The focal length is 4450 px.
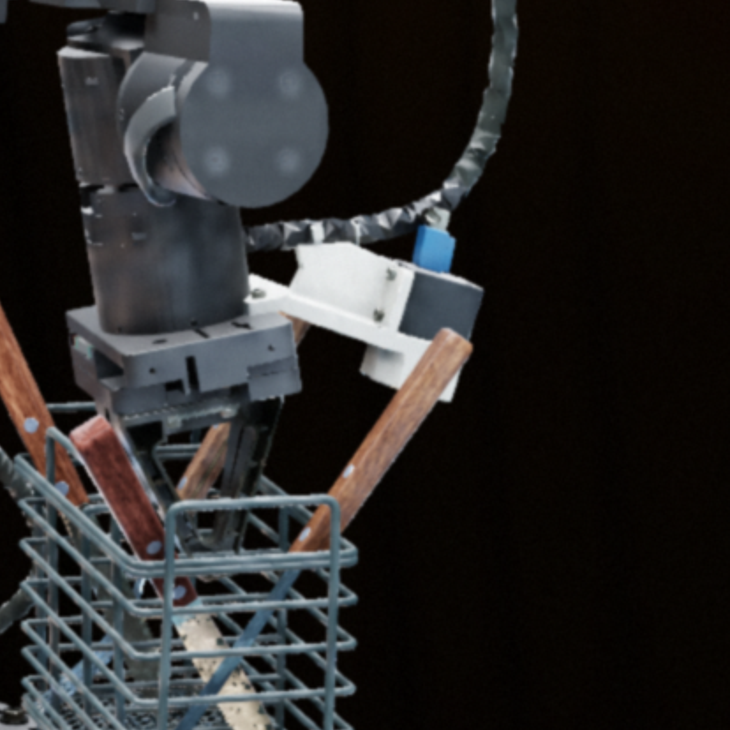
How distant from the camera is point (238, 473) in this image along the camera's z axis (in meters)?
1.650

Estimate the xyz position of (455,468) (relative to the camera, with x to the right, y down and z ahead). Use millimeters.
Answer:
(68, 77, 3326)

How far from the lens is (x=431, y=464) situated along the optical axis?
131.30 inches

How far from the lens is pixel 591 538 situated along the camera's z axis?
3214mm

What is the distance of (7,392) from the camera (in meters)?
1.731

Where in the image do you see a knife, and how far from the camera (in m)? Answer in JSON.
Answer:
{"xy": [457, 350], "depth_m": 1.589}

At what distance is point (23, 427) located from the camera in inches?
68.09

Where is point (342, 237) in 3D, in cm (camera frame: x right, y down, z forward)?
(-0.8, -4.8, 165.6)

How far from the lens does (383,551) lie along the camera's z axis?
344.7 centimetres

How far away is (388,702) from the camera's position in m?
3.493

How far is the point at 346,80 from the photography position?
3330 mm
